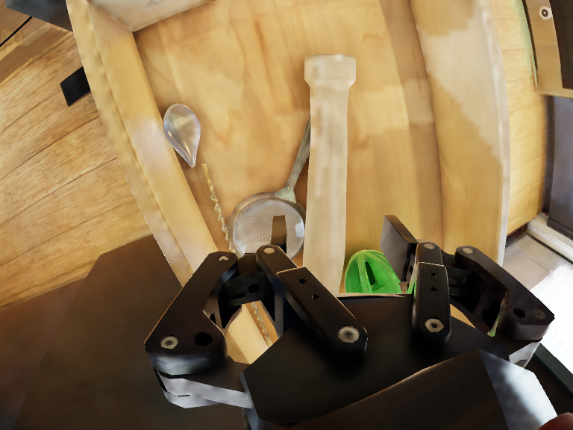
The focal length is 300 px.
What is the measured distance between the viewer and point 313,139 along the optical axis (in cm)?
22.1

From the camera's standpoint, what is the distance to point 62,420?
25.3cm

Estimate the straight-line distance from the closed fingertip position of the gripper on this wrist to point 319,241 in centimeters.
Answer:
7.3

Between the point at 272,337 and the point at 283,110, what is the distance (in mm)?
249

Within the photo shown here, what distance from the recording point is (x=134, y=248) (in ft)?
2.305

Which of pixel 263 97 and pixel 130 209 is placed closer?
pixel 263 97

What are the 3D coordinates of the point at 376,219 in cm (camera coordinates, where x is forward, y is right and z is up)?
(29.2, 9.2, -0.4)

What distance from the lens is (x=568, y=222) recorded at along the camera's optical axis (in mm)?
1008

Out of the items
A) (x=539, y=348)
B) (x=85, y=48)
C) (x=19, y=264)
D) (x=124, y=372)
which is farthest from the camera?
(x=19, y=264)

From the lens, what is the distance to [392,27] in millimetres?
220

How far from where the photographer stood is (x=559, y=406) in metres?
0.162

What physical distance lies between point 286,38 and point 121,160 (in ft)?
0.528

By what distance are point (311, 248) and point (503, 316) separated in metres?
0.180

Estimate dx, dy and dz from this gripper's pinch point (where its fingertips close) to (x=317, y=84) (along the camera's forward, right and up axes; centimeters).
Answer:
(2.7, -0.6, 10.2)

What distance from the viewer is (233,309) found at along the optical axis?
0.396ft

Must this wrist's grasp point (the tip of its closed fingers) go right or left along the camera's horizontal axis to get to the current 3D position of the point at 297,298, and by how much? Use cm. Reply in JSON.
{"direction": "left", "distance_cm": 2.5}

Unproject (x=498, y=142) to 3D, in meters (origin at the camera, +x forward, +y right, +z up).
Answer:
(0.187, 0.168, 0.058)

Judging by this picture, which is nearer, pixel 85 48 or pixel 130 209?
pixel 85 48

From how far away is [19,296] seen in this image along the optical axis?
82.9cm

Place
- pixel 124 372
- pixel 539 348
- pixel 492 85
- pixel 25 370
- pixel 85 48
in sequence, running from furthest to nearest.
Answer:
pixel 25 370 > pixel 124 372 > pixel 539 348 > pixel 492 85 > pixel 85 48

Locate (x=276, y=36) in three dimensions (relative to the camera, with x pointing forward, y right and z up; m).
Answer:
(0.208, -0.008, 0.143)

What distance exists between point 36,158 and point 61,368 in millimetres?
684

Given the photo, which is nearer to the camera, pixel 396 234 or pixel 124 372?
pixel 396 234

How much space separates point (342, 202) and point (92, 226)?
883mm

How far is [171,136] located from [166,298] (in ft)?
1.139

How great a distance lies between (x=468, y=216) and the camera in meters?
0.260

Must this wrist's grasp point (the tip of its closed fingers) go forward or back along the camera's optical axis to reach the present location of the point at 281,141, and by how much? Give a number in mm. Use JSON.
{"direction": "forward", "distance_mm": 71}
